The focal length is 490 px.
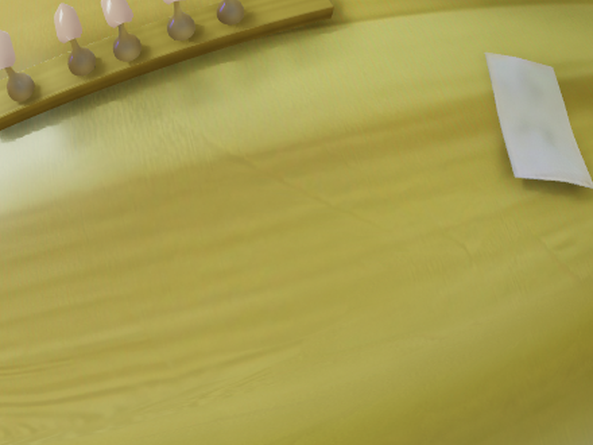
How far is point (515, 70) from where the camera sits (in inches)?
7.37

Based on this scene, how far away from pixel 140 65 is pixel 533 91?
0.159m

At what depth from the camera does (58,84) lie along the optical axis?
0.156 m

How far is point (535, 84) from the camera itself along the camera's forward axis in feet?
0.613

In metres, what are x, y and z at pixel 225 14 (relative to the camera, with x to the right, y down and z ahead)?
(-0.026, -0.076, 0.165)

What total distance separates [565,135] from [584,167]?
1.7 cm

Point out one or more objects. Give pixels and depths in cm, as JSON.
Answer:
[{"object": "wooden nail tip holder", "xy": [309, 2], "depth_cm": 17.8}, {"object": "white paper rectangle", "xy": [542, 124], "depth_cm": 18.0}]

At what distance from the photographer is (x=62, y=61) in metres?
0.159

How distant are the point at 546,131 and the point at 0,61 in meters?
0.205

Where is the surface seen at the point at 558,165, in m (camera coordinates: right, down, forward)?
(0.102, -0.021, 0.169)

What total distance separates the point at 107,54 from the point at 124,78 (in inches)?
0.45

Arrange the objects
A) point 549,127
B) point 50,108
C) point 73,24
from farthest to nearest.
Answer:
point 549,127, point 50,108, point 73,24

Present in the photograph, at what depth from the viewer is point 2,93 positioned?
0.501 feet

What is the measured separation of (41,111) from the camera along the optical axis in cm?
15.8

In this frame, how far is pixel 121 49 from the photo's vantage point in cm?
15.6

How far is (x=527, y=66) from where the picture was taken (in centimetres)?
18.9

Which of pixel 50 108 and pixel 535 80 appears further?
pixel 535 80

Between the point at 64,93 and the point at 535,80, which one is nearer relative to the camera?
the point at 64,93
